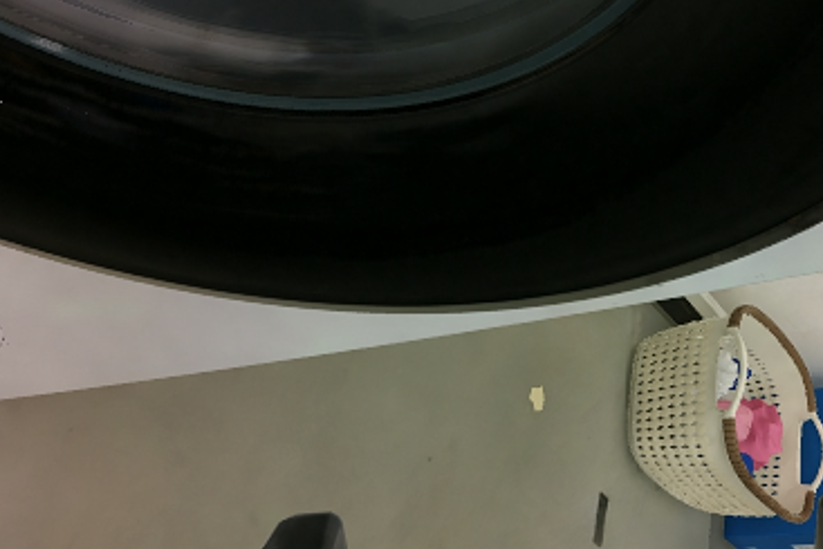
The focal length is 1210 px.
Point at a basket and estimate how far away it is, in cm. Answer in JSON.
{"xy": [792, 411], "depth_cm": 168.8}
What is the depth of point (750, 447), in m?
1.608
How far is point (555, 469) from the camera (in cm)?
134.9
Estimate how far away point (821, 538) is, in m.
0.095
